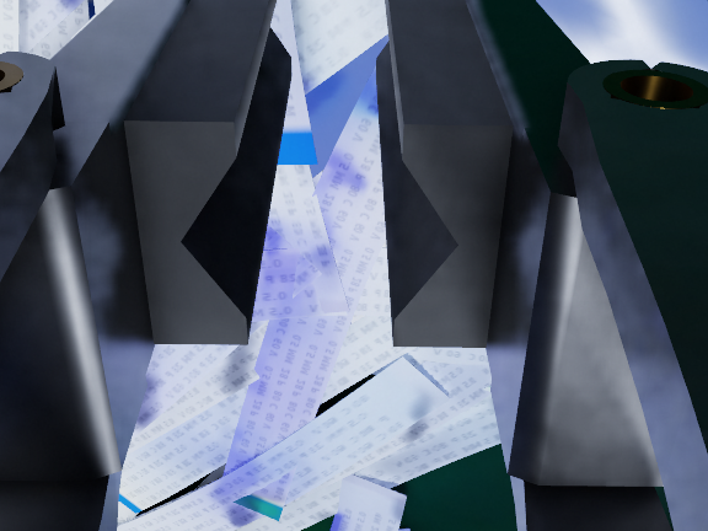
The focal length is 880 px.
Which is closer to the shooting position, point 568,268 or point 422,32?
point 568,268

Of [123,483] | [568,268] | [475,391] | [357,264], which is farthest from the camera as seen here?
[123,483]

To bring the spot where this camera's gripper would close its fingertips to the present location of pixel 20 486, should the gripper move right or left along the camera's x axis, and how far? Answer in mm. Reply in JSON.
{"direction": "left", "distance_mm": 20}

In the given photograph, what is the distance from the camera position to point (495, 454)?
213mm

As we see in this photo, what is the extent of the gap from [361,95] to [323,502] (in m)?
0.119

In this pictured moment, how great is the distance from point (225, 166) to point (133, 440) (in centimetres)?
17.1

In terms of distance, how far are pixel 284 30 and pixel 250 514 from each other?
13.0 centimetres

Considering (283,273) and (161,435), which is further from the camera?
(161,435)

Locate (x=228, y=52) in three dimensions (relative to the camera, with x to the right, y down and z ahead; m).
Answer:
(-0.010, -0.018, 0.072)

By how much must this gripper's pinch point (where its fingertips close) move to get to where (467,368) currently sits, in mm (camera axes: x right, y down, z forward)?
(28, 57, 83)

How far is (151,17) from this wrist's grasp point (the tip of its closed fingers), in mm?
43

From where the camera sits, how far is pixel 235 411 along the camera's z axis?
0.690ft

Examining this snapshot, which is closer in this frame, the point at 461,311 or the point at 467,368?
the point at 461,311

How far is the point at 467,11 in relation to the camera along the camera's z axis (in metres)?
0.082

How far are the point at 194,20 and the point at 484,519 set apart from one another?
17.7cm

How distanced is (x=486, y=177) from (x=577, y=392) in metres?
0.016

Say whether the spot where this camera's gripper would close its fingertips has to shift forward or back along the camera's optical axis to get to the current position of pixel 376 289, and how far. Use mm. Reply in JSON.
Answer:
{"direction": "forward", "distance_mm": 70}

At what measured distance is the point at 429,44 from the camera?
2.92 inches

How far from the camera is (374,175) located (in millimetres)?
168

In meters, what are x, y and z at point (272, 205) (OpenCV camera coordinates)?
(-0.016, -0.012, 0.175)

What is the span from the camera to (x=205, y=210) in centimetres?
7.2

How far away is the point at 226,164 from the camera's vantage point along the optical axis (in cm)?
6.2

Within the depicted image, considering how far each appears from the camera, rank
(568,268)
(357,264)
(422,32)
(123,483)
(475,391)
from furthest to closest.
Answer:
1. (123,483)
2. (475,391)
3. (357,264)
4. (422,32)
5. (568,268)

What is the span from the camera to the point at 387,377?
0.649ft

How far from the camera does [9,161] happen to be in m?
0.041

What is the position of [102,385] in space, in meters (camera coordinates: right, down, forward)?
(-0.016, 0.008, 0.056)

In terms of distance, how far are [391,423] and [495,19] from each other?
14.0 centimetres
